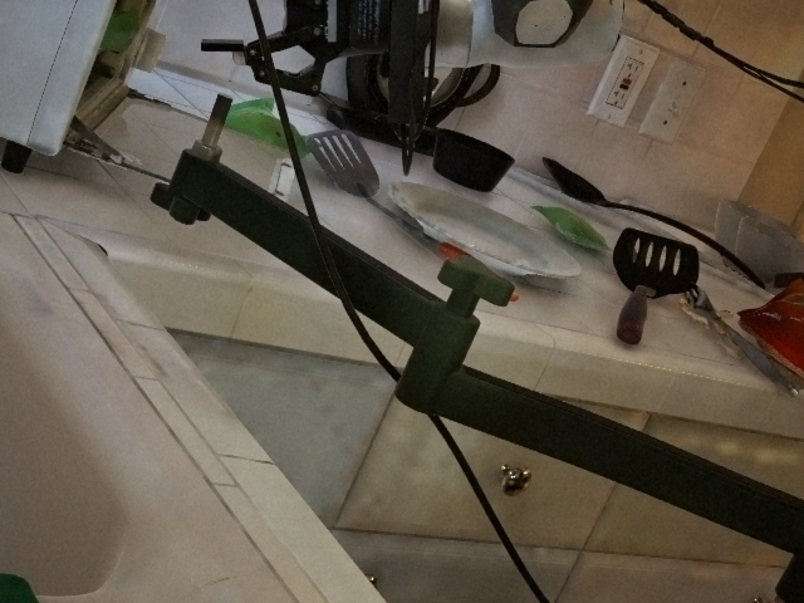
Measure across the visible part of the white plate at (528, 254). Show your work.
Real span ≈ 20.4 cm
Edges: (387, 186), (571, 278)
Span in pixels = √((571 − 387)² + (278 − 186)²) = 206 px
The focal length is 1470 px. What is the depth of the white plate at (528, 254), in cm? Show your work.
Distance from the camera = focal length × real span ÷ span in pixels = 1470 × 20.4 ÷ 206 = 145.6 cm
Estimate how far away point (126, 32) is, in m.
1.238
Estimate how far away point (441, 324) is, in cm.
70.1
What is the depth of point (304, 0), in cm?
124.0
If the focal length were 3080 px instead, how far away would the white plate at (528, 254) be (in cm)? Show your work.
Distance from the camera = focal length × real span ÷ span in pixels = 3080 × 20.4 ÷ 206 = 305.0 cm
